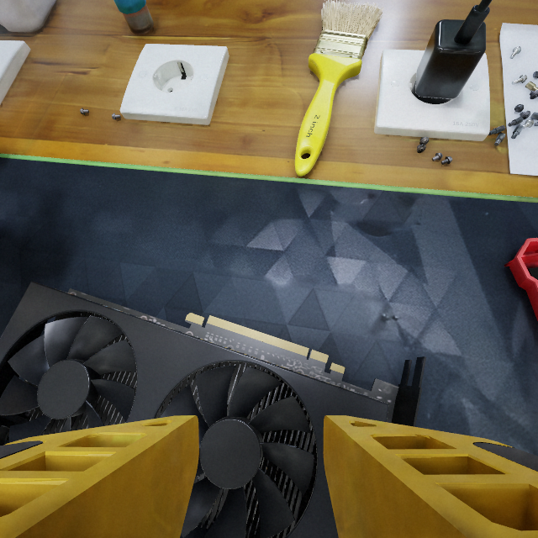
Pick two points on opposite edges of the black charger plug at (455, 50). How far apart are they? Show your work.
Physical size ≈ 3.9 cm
Opposite edges: (429, 39), (479, 60)
Apparent size = √((479 - 429)² + (60 - 39)²) = 54 px
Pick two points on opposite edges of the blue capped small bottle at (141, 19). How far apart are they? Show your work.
Physical size ≈ 2.6 cm
Opposite edges: (127, 25), (151, 16)
Apparent size = √((151 - 127)² + (25 - 16)²) = 26 px
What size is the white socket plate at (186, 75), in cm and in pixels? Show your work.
Physical size ≈ 8.6 cm
Opposite edges: (129, 79), (221, 86)
Apparent size = √((221 - 129)² + (86 - 79)²) = 92 px
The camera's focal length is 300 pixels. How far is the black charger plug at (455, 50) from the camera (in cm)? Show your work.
Depth = focal length × physical size / apparent size = 300 × 3.9 / 54 = 21.7 cm
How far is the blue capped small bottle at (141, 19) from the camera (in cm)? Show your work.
Depth = focal length × physical size / apparent size = 300 × 2.6 / 26 = 30.0 cm
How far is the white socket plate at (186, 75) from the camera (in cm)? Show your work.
Depth = focal length × physical size / apparent size = 300 × 8.6 / 92 = 28.0 cm
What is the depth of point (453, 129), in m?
0.23
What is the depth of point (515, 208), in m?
0.21
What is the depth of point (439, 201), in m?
0.22
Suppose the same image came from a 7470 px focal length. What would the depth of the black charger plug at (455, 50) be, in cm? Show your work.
Depth = focal length × physical size / apparent size = 7470 × 3.9 / 54 = 539.5 cm
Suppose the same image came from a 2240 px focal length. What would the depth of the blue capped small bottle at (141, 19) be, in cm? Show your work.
Depth = focal length × physical size / apparent size = 2240 × 2.6 / 26 = 224.0 cm
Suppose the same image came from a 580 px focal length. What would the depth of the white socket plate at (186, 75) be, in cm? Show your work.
Depth = focal length × physical size / apparent size = 580 × 8.6 / 92 = 54.2 cm
